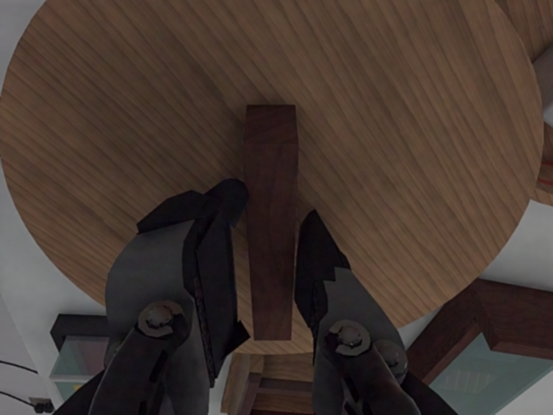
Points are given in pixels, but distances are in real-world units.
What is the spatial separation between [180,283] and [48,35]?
7.2 centimetres

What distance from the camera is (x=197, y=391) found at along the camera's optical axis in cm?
9.8

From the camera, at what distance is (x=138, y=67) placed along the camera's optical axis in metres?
0.109

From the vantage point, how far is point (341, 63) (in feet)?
0.357

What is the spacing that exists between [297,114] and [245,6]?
1.25 inches

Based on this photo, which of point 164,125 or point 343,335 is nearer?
point 343,335

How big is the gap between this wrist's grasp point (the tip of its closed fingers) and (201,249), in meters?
0.047

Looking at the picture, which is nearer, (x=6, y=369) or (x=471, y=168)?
(x=471, y=168)

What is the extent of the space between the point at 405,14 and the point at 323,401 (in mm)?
97

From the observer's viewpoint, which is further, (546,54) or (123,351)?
(546,54)

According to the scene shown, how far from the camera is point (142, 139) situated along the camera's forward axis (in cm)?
12.3

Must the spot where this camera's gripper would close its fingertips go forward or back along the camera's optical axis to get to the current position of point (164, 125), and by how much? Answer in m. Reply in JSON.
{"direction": "back", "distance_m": 0.019}

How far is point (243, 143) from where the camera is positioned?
0.099 m

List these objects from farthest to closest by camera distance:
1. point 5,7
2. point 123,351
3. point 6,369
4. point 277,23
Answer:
point 6,369, point 5,7, point 277,23, point 123,351

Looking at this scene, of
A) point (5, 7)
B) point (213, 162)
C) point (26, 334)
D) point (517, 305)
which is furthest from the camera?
point (26, 334)

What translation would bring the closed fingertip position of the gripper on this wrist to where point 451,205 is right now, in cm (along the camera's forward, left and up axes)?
(0.1, -6.1, 0.8)

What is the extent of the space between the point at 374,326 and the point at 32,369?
75.25 inches

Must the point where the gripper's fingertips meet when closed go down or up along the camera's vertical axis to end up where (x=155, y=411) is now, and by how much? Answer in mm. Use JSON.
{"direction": "down", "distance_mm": 29}

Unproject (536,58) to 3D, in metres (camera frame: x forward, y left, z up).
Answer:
(0.178, -0.113, 0.065)

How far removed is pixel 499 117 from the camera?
0.391 ft

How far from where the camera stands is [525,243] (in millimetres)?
256

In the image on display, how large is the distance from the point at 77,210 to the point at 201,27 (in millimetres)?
77

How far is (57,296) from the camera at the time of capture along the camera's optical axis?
28.3 cm

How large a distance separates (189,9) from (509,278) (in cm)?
26.9

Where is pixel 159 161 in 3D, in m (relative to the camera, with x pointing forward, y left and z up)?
(0.128, 0.037, 0.015)

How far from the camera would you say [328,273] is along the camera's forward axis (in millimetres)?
112

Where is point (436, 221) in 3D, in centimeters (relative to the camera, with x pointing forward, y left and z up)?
(14.4, -5.7, -0.5)
